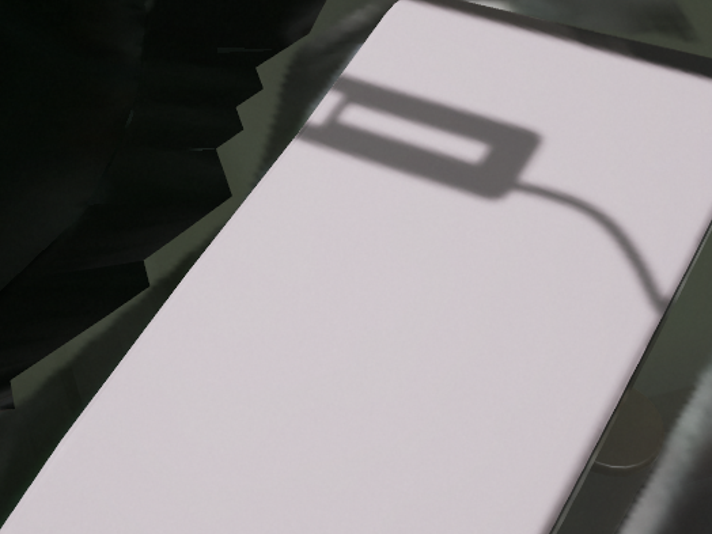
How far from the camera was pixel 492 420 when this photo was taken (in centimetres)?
21.3

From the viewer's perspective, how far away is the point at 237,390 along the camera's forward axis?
0.689 feet

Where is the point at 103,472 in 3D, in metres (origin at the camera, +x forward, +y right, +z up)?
(0.200, -0.031, -0.025)

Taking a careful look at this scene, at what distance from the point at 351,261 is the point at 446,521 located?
4.1 centimetres

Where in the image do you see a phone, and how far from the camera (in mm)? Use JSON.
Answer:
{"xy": [442, 190], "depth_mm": 237}

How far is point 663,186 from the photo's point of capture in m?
0.24

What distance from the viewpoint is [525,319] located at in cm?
22.4

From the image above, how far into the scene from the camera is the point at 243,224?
0.23 m

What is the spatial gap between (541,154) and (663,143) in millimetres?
20

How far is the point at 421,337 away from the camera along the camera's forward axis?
220 mm

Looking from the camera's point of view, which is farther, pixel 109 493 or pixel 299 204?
pixel 299 204

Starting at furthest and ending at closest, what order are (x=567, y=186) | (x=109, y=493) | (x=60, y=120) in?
(x=567, y=186), (x=60, y=120), (x=109, y=493)

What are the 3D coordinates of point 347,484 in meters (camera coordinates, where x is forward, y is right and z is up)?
(0.204, -0.001, -0.027)

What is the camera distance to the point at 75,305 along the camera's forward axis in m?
0.22

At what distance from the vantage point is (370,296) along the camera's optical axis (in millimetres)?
223

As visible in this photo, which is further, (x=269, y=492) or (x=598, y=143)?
(x=598, y=143)

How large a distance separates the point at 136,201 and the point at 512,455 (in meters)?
0.06
